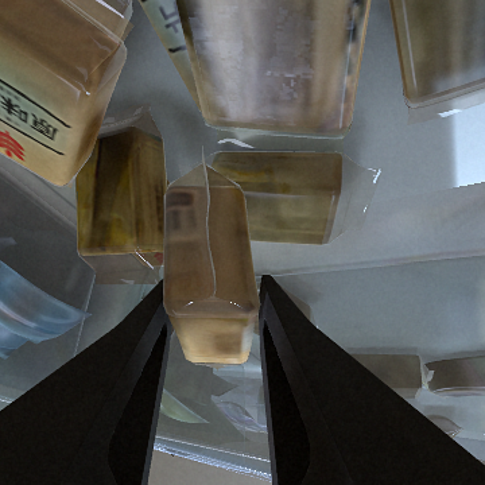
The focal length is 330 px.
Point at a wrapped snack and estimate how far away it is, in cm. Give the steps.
Location: (193, 232)
Edges: (163, 264), (251, 252)
Span in pixels = √((251 − 163)² + (264 − 252)²) = 89 px
True span ≈ 2.7 cm
Distance = focal length × true span / span in pixels = 330 × 2.7 / 89 = 10.0 cm
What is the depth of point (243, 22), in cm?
7.7
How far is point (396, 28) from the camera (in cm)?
10.0
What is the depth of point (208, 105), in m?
0.097
